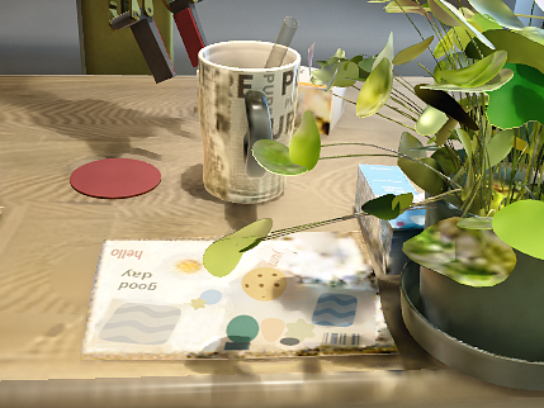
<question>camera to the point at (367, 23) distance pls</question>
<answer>around 87 inches</answer>
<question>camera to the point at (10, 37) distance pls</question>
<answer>around 77 inches</answer>
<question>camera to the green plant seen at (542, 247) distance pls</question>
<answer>around 13 inches</answer>
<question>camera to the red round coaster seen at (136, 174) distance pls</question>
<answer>around 29 inches</answer>
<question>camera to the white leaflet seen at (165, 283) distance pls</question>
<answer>around 22 inches</answer>
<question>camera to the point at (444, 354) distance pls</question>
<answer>around 19 inches</answer>
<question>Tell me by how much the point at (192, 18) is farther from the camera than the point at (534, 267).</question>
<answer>around 12 inches</answer>
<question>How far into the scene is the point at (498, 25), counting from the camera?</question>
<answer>around 18 inches</answer>
